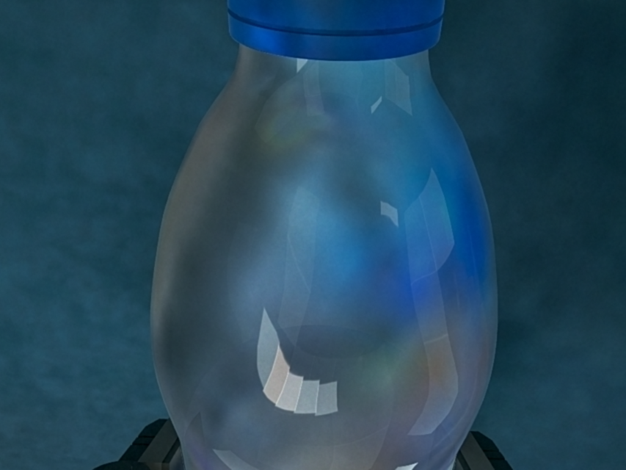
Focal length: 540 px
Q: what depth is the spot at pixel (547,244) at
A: The spot at pixel (547,244) sits about 13.8 cm away.
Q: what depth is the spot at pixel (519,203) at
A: The spot at pixel (519,203) sits about 13.2 cm away.
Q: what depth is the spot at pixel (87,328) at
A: The spot at pixel (87,328) sits about 16.2 cm away.
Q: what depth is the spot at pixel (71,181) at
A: The spot at pixel (71,181) sits about 13.4 cm away.
